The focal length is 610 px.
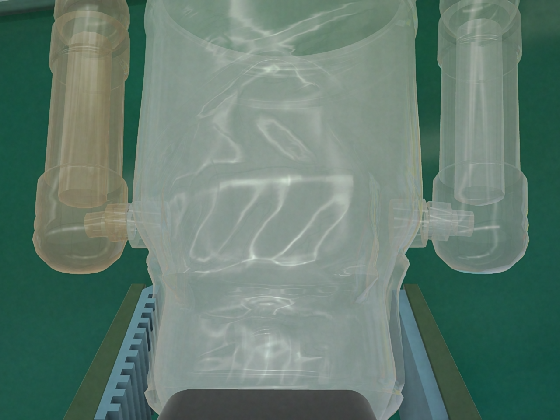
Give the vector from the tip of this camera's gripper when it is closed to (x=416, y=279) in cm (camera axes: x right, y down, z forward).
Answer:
(5.5, -0.2, 8.2)

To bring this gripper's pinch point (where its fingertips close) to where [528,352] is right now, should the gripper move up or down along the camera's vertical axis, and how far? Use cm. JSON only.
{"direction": "down", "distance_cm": 2.3}

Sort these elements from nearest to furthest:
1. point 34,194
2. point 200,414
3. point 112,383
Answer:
point 200,414
point 112,383
point 34,194

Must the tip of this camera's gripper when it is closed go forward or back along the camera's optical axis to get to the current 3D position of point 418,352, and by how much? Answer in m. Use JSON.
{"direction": "back", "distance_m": 0.028}

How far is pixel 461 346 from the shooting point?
0.745ft

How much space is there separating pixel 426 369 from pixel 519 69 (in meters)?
0.210

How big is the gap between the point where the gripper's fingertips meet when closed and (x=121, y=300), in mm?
103

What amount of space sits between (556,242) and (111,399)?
0.638 ft

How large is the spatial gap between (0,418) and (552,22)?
30.3 cm

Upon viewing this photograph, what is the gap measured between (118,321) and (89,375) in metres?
0.018

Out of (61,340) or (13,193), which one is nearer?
(61,340)

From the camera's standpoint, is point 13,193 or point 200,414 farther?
point 13,193

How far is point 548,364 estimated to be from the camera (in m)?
0.222

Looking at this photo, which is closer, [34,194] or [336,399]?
[336,399]

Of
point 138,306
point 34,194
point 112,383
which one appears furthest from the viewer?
point 34,194

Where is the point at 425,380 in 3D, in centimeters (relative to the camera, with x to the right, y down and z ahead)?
(2.9, 3.4, 12.3)

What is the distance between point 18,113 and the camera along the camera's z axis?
0.290 meters

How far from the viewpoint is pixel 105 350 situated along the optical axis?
0.130 meters

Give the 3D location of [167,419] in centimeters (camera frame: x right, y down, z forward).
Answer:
(-1.1, 2.1, 6.0)

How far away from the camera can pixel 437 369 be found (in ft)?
0.409

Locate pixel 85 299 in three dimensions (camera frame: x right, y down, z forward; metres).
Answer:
(-0.078, 0.036, 0.243)

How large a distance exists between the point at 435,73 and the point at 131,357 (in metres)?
0.216

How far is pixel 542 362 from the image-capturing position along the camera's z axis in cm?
22.3

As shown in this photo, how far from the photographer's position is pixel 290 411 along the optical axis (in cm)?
6.2

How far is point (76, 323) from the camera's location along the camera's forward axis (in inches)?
9.37

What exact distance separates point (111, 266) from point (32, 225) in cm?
4.1

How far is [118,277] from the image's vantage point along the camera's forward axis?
0.247m
